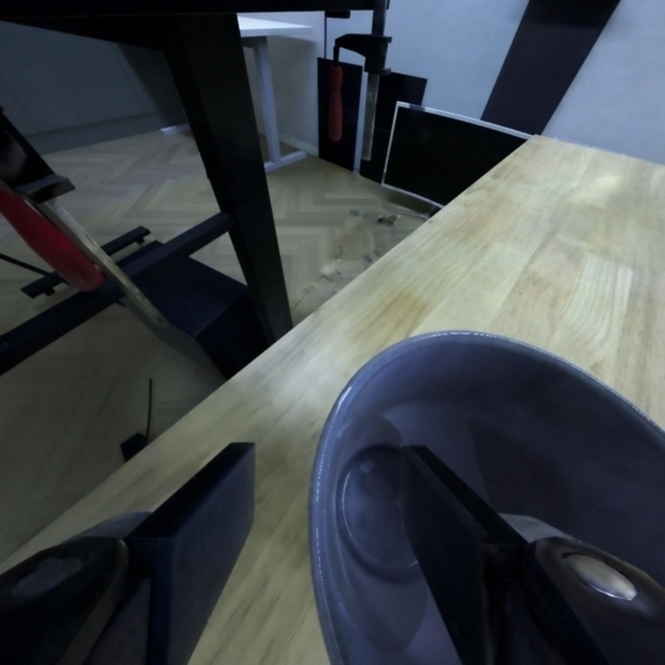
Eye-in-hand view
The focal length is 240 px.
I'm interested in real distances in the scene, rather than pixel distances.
Can you measure point (574, 275) to point (218, 52)?
roughly 45.9 cm
What's the spatial distance between point (169, 288) and point (282, 369)?
About 59.0 cm apart.
nearer the camera? point (574, 275) or point (218, 52)
point (218, 52)
point (169, 288) further from lens than point (282, 369)
yes
Which is the far one, point (484, 60) or point (58, 391)?
The more distant is point (484, 60).
Point (62, 369) is how far from the camera?
I'd say 91.4 cm.
